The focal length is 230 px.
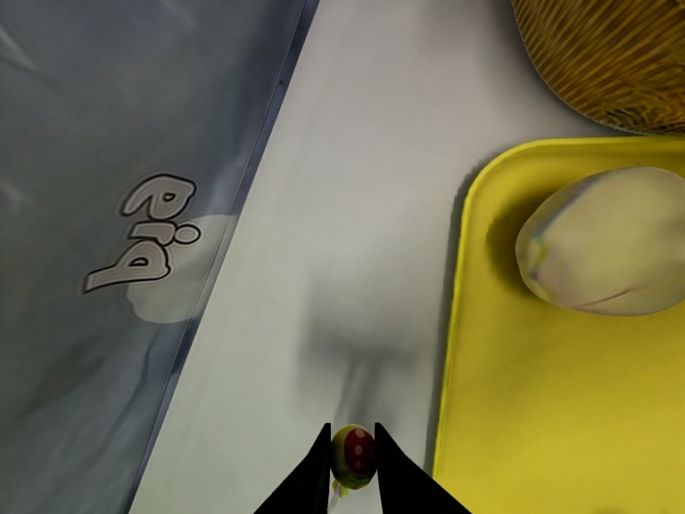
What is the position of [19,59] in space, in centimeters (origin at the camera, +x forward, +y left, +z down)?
(8.5, 11.9, -7.2)

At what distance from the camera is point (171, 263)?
0.209m

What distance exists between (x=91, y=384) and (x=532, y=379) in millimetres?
356

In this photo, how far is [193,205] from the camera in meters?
0.199

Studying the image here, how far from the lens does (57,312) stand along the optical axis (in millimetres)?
139

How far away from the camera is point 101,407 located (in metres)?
0.220

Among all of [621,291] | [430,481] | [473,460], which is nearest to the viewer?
[430,481]

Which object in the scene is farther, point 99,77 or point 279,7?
point 279,7

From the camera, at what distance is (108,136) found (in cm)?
11.3

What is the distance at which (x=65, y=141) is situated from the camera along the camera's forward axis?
0.327ft

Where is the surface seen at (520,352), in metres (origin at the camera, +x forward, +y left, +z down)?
(0.168, -0.129, 0.070)

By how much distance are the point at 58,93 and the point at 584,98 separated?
0.262 meters

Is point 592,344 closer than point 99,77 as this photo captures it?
No

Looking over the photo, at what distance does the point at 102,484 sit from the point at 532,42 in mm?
538

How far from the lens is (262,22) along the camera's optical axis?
176 mm

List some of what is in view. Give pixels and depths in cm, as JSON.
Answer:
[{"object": "lollipop", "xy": [352, 451], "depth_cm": 11.3}, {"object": "pale round vegetable", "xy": [600, 235], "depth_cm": 9.9}]

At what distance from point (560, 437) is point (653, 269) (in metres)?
0.149

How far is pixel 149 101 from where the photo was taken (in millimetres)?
126
